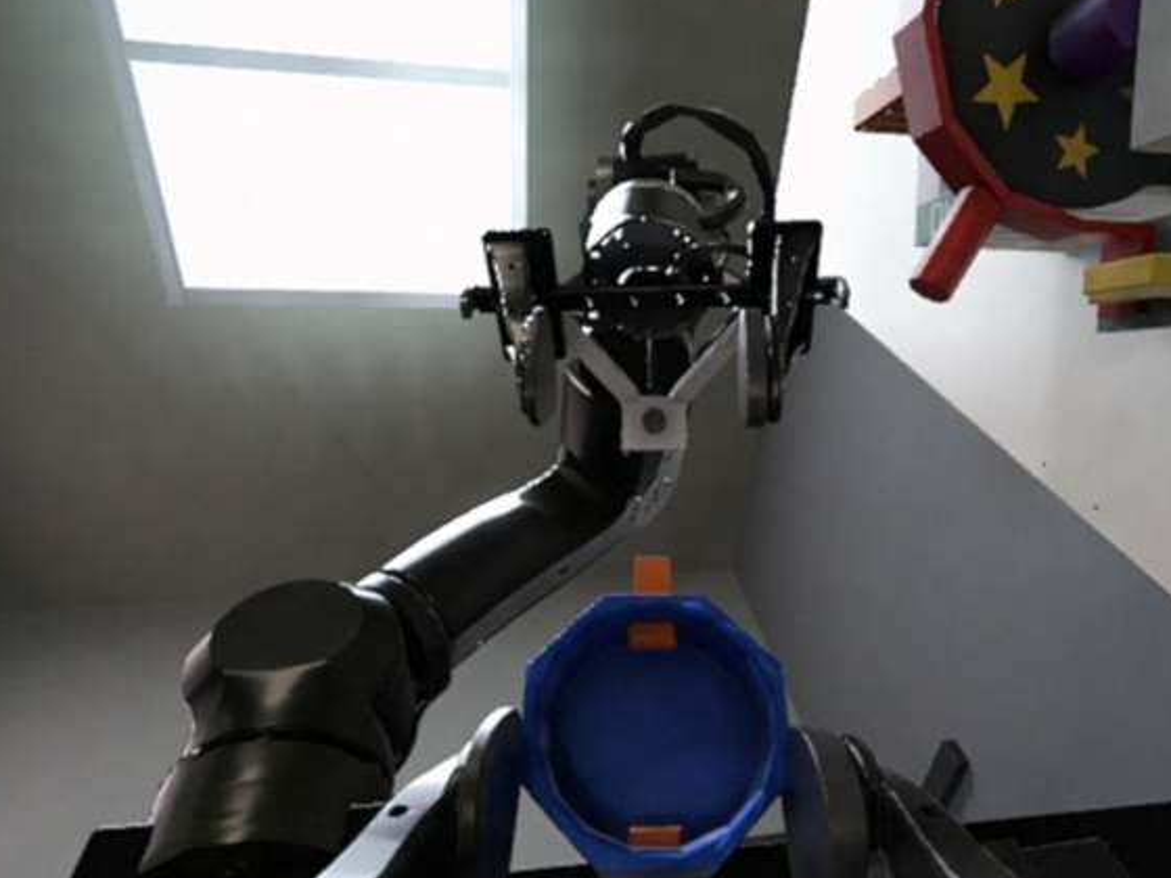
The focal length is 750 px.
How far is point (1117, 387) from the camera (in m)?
0.424
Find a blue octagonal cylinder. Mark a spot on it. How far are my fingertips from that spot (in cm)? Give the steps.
Where the fingertips would meet: pixel (657, 735), depth ≈ 17.7 cm
Blue octagonal cylinder: pixel (657, 747), depth ≈ 18.6 cm
Forward = object depth - fingertip depth = 18.6 - 17.7 = 0.9 cm
Right of the fingertips ≈ 0.0 cm
Down from the fingertips ≈ 0.6 cm
Total distance = sqrt(forward^2 + right^2 + down^2) = sqrt(0.9^2 + 0.0^2 + 0.6^2) = 1.1 cm
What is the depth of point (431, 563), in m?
0.422
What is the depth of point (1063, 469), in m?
0.466
